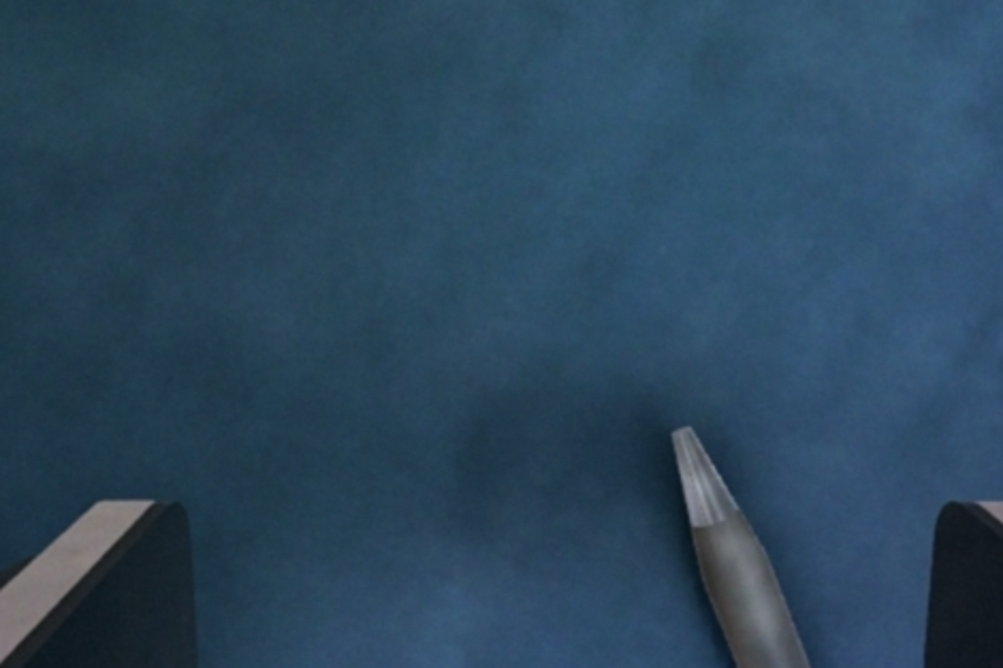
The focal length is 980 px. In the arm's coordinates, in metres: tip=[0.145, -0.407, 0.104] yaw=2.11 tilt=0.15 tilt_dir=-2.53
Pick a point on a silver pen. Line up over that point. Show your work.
Silver pen: at (771, 643)
Spot straight below the gripper: (547, 480)
Gap right in the picture ≈ 0.031 m
Gap up in the picture ≈ -0.021 m
Picture right, in the arm's axes = (cos(yaw), sin(yaw)) = (cos(2.11), sin(2.11)) = (-0.513, 0.858)
Picture up, in the arm's axes = (-sin(yaw), cos(yaw)) = (-0.858, -0.513)
Move = gap right × picture right + gap up × picture up = 0.031 × (-0.513, 0.858) + (-0.021) × (-0.858, -0.513) = (0.002, 0.037) m
New position = tip + move = (0.145, -0.407) + (0.002, 0.037) = (0.147, -0.370) m
Length of the move = √(0.002² + 0.037²) = 0.037 m
Lined up to begin with (within 0.02 m)? 0.037 ≥ 0.02, so no
